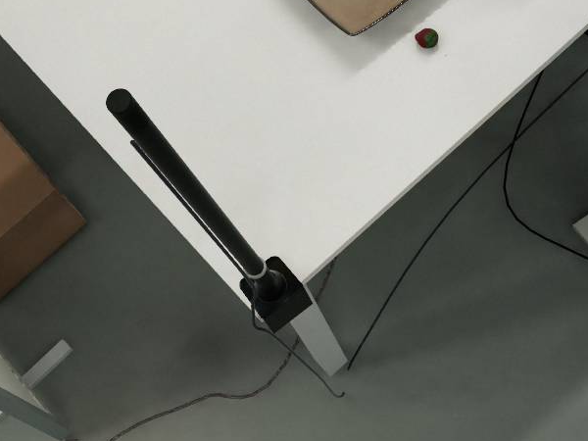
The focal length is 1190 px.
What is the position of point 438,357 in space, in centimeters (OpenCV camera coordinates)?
(29.7, 28.2, 248.1)

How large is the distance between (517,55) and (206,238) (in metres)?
0.557

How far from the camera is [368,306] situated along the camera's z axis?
2.540m

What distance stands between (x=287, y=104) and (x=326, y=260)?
26.7 centimetres

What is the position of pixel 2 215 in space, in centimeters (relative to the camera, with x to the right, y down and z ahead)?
(-62.4, -1.1, 250.6)

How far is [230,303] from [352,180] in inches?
33.02

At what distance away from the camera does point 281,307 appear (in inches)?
69.92

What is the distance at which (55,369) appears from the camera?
2.606m

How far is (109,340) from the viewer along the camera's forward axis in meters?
2.609

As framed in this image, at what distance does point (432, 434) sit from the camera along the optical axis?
2.432 metres

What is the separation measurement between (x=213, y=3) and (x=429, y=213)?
829 mm

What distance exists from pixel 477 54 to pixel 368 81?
172mm

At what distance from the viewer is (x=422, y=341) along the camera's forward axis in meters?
2.497

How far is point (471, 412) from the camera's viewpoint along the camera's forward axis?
95.83 inches

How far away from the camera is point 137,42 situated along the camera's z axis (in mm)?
1965

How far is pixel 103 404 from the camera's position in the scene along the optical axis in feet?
8.407

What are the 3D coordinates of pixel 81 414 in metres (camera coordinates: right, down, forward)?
(-0.461, 0.421, 2.563)

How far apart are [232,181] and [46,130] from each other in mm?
1089
